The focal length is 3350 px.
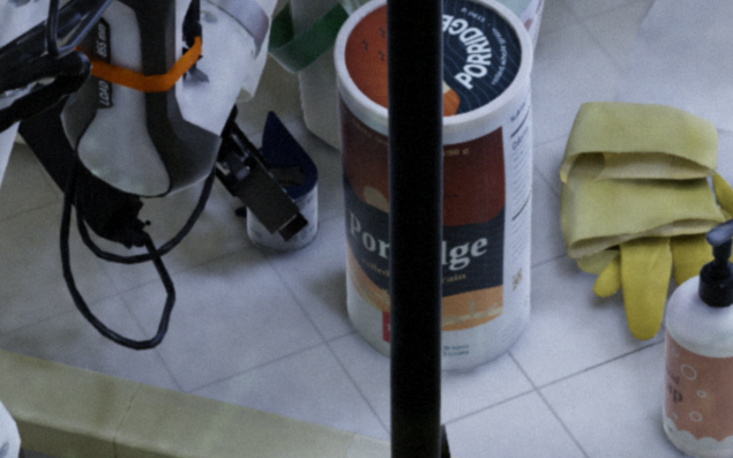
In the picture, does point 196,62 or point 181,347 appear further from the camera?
point 181,347

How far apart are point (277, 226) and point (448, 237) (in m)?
0.137

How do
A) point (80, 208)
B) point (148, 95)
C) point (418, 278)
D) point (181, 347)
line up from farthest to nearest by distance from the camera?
1. point (181, 347)
2. point (80, 208)
3. point (148, 95)
4. point (418, 278)

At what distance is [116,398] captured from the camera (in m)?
2.287

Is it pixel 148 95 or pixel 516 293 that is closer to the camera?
pixel 148 95

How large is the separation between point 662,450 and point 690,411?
0.167 ft

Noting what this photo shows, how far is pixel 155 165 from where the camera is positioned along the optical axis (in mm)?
2056

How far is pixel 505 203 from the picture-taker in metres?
2.211

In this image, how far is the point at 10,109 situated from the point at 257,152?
0.675 metres

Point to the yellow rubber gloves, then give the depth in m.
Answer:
[613,165], 2.399 m

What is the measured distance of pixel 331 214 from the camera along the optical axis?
7.936 ft

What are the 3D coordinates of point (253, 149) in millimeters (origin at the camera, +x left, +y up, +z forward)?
(78, 55, 2296)

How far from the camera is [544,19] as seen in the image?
101.22 inches

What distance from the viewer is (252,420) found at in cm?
227.0

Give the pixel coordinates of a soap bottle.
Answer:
(732,377)

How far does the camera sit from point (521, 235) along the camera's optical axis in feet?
7.399

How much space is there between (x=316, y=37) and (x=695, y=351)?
1.195 feet

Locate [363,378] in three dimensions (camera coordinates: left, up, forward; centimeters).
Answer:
(0.2, -10.3, 230.0)

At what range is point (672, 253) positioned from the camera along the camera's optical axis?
234.1 cm
